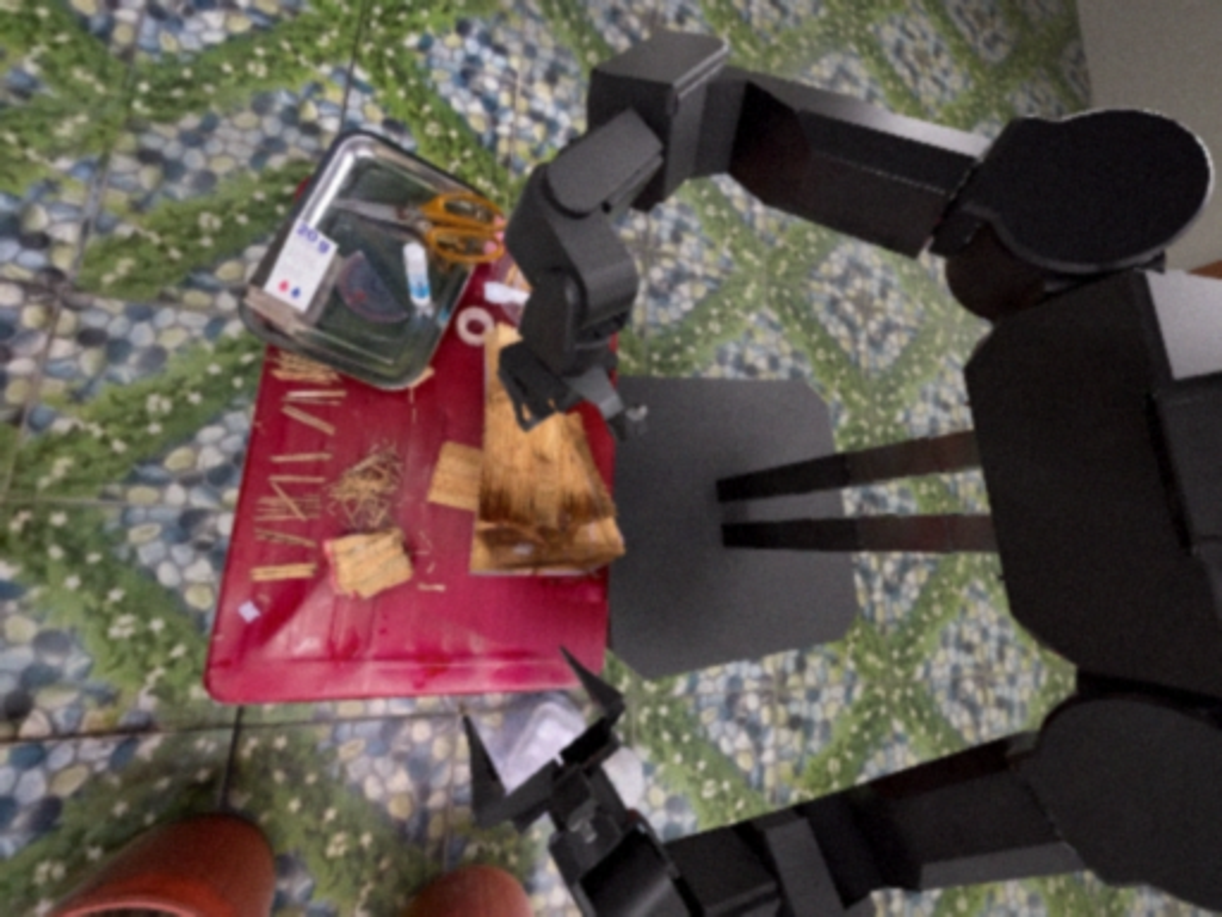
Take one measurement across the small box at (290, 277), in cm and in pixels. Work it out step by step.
True size ≈ 11.5 cm
Opposite edges: (265, 314), (321, 235)
Size in pixels = √((321 − 265)² + (314 − 235)²) = 97 px
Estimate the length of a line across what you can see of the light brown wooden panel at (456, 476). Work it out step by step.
True size ≈ 8.0 cm
Opposite edges: (450, 506), (463, 444)
Size in pixels = √((463 − 450)² + (506 − 444)²) = 63 px
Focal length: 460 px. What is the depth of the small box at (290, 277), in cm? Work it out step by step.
Depth = focal length × true size ÷ size in pixels = 460 × 11.5 ÷ 97 = 54.5 cm
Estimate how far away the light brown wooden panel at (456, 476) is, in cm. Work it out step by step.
Depth = focal length × true size ÷ size in pixels = 460 × 8.0 ÷ 63 = 58.4 cm
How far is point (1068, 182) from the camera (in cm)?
32.4
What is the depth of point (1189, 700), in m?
0.284
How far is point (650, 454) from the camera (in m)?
0.950
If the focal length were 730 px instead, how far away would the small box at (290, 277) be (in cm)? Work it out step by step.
Depth = focal length × true size ÷ size in pixels = 730 × 11.5 ÷ 97 = 86.5 cm
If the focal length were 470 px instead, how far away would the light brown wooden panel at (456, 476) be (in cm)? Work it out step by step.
Depth = focal length × true size ÷ size in pixels = 470 × 8.0 ÷ 63 = 59.7 cm
